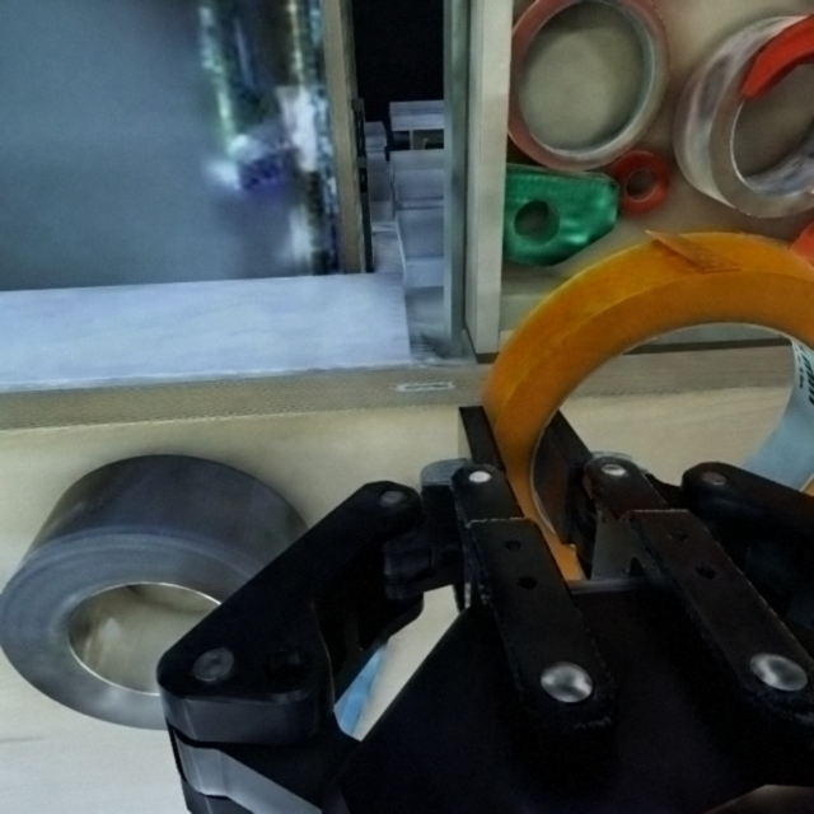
Operator: How far ahead along the tool axis is the small red tape roll at column 632, row 164 from the TCP?
Robot: 21.7 cm forward.
Operator: Would the gripper still be short of the red tape dispenser at column 706, row 90 after advancing 40 cm in the direction it points? Reply YES or NO.
Robot: NO
Operator: The small red tape roll at column 632, row 164: left or right of the hand?
Robot: The small red tape roll at column 632, row 164? right.
Operator: does the tool need to go right to center on the red tape dispenser at column 706, row 90
Reply YES or NO.
Robot: YES
Operator: Up or down, and how much, to bring the fingers in line with the small red tape roll at column 632, row 164 in the wrist camera picture?
Robot: Approximately 6.5 cm up.
